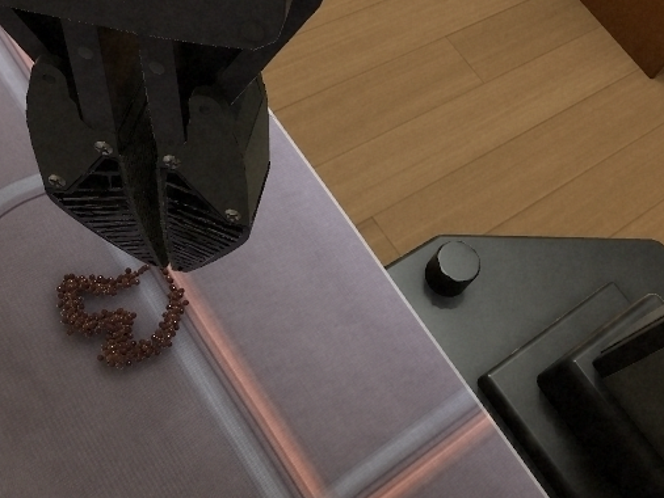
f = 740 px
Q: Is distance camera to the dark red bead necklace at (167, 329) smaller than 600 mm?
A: Yes
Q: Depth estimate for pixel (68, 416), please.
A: About 282 mm.
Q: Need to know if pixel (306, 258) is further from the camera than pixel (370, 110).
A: No
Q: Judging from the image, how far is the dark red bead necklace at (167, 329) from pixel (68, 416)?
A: Just about 46 mm.
